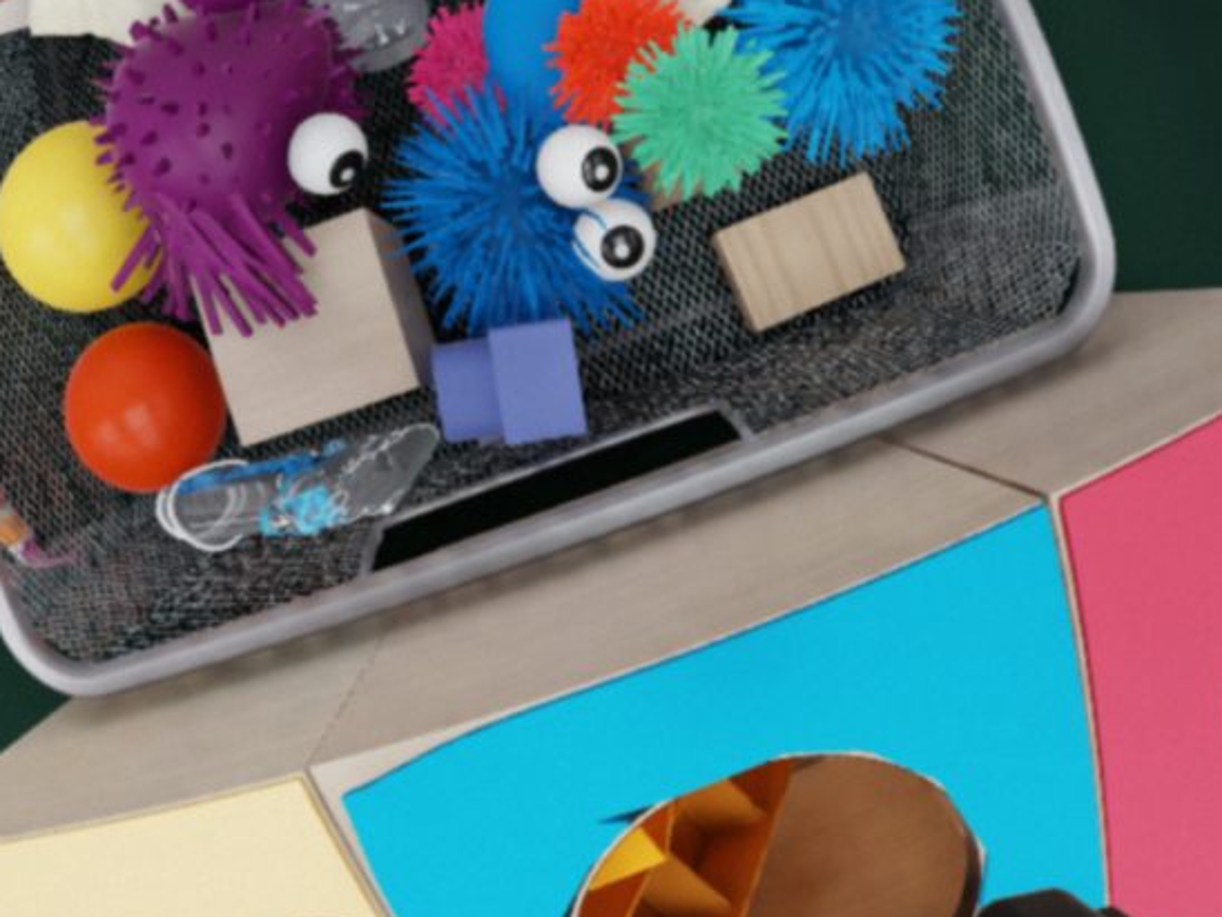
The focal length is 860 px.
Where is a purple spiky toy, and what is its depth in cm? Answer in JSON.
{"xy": [208, 159], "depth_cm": 18.7}
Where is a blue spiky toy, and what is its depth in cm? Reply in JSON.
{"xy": [536, 239], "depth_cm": 21.3}
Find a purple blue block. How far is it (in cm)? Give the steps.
Pixel: (538, 404)
Edges: (437, 396), (579, 374)
Size in the image = √((579 − 437)² + (396 − 374)²) = 144 px
True size ≈ 3.6 cm
Depth = focal length × true size ÷ size in the image = 860 × 3.6 ÷ 144 = 21.5 cm
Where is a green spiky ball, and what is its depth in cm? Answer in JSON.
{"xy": [708, 126], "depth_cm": 19.0}
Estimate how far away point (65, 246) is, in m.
0.208
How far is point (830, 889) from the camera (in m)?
0.212
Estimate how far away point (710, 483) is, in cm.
19.7
